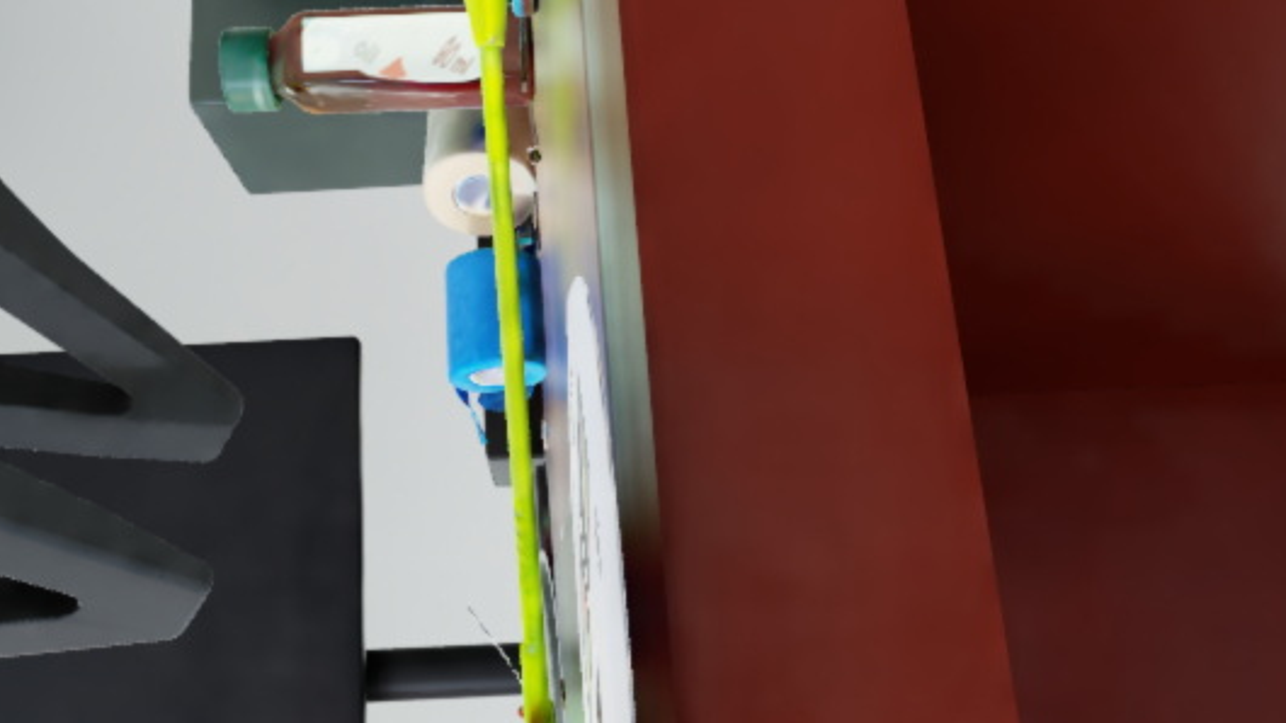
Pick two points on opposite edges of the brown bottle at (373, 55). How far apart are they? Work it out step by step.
Actual size ≈ 4.3 cm
Edges: (372, 7), (376, 111)
Apparent size = √((376 − 372)² + (111 − 7)²) = 104 px
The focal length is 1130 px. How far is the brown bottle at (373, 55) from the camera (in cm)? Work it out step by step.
Depth = focal length × actual size / apparent size = 1130 × 4.3 / 104 = 46.7 cm
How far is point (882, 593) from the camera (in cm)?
13.6
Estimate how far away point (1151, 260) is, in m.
0.581
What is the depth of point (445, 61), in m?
0.467
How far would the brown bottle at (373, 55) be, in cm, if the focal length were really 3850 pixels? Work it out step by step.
Depth = focal length × actual size / apparent size = 3850 × 4.3 / 104 = 159.2 cm
